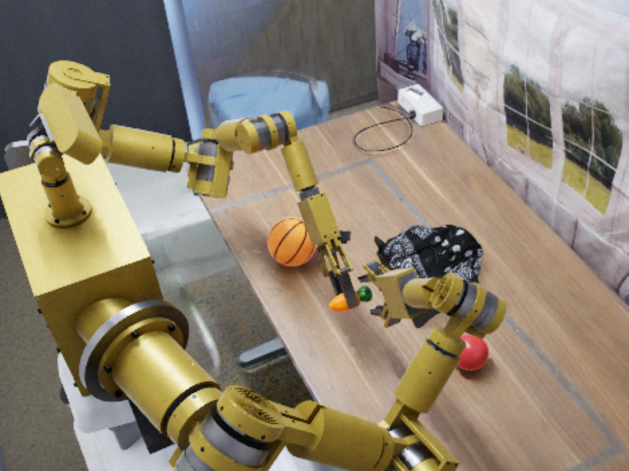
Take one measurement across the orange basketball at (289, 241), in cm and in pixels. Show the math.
Physical size ≈ 11.3 cm
Opposite edges: (279, 220), (300, 264)
Apparent size = √((300 - 279)² + (264 - 220)²) = 49 px
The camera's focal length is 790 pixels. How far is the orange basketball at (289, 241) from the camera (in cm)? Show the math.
Depth = focal length × physical size / apparent size = 790 × 11.3 / 49 = 182.2 cm
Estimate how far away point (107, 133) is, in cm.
168.1
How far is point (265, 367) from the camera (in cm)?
278.4
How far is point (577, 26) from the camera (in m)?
1.54
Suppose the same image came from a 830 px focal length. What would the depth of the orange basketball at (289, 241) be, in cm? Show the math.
Depth = focal length × physical size / apparent size = 830 × 11.3 / 49 = 191.4 cm
